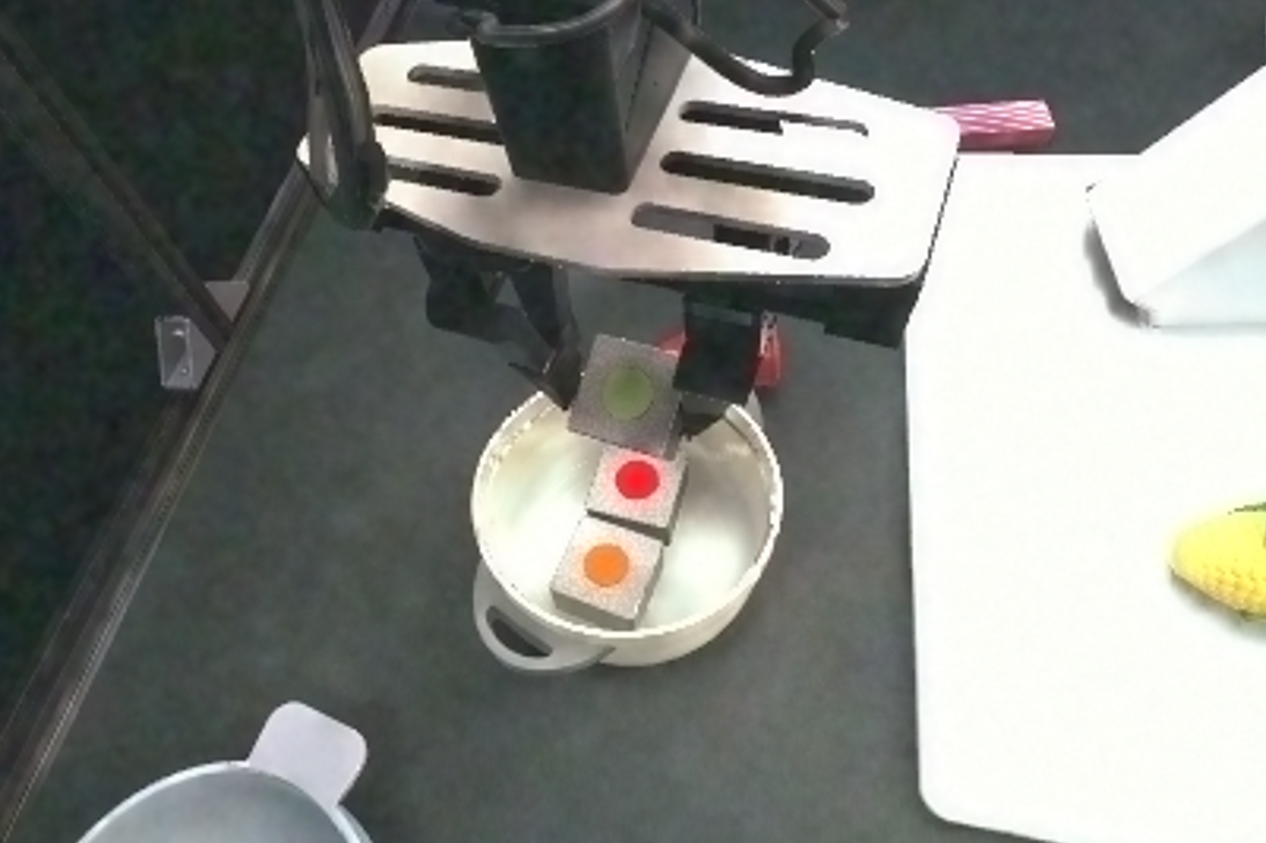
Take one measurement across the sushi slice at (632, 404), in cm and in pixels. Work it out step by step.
Actual size ≈ 3.7 cm
Opposite edges: (619, 447), (650, 346)
Size in the image = √((650 - 619)² + (447 - 346)²) = 106 px
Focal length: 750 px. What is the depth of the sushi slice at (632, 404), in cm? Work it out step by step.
Depth = focal length × actual size / size in the image = 750 × 3.7 / 106 = 26.2 cm
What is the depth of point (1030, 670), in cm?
27.3
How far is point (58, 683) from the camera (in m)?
0.319
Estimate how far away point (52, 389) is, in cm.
33.8
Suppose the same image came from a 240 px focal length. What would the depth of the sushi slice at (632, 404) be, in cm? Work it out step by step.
Depth = focal length × actual size / size in the image = 240 × 3.7 / 106 = 8.4 cm
